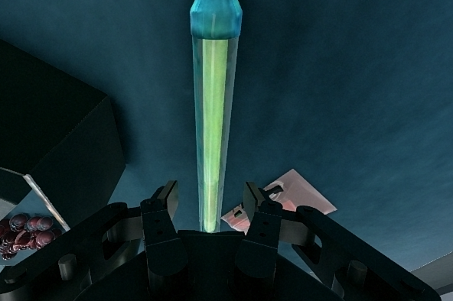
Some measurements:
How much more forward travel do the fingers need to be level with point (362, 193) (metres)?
around 0.088m
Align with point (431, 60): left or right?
right
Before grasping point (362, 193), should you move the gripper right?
yes
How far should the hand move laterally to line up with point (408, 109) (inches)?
right: 6.9in
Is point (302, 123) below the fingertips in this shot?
no
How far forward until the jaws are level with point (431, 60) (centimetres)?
around 1.5cm
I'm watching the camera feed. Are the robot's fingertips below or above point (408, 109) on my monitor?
below
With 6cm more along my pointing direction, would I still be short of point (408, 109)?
no
